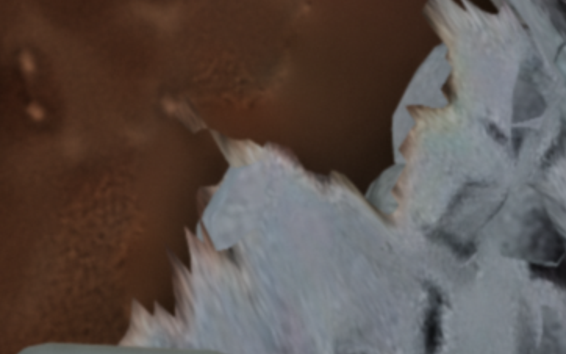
**Question:** What depth does the camera see pixel x=286, y=240 at?
**Answer:** 18 cm

**Question:** I need to know which of pixel x=272, y=119 and pixel x=419, y=314 is farther from the camera.
**Answer:** pixel x=272, y=119

**Question:** Please compare pixel x=196, y=293 and pixel x=63, y=108 and say which is nearer to the camera.
**Answer:** pixel x=196, y=293

**Question:** Please tell me the depth of pixel x=128, y=213 as seen from the camera.
**Answer:** 20 cm

**Question:** Estimate, in the real 3D scene, the distance from pixel x=128, y=213 to pixel x=196, y=293.
**Answer:** 3 cm

